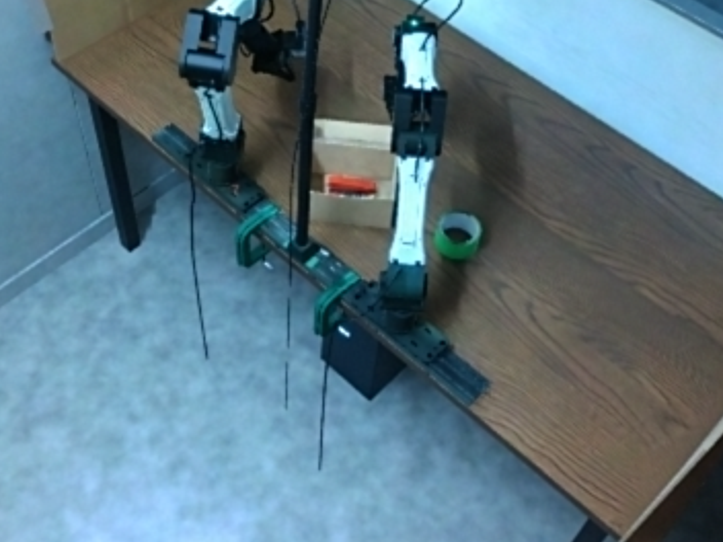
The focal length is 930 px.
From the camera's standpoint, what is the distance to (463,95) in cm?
220.6

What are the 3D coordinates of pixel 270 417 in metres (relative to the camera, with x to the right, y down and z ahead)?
(-0.241, 0.385, 2.517)

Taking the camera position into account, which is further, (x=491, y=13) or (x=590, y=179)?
(x=491, y=13)

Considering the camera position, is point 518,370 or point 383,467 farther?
point 383,467

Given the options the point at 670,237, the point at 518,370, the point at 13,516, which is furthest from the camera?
the point at 13,516

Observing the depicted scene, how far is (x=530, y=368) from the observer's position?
1.803 m

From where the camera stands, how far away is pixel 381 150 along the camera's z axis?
6.445 feet

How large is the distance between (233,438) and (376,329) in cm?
81.3

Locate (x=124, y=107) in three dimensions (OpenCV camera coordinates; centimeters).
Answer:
(-54.3, -37.4, 211.1)

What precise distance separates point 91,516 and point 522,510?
1.069 meters

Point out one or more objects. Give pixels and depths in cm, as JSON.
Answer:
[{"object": "green tape roll", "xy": [448, 220], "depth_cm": 195.5}]

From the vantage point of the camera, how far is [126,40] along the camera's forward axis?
2.237 m

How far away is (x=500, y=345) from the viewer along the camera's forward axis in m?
1.826

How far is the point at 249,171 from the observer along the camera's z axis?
2.029m

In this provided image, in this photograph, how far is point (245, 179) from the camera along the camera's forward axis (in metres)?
1.971

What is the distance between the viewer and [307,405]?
2.544m

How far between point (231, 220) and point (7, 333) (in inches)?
28.11

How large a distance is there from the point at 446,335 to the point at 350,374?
750mm
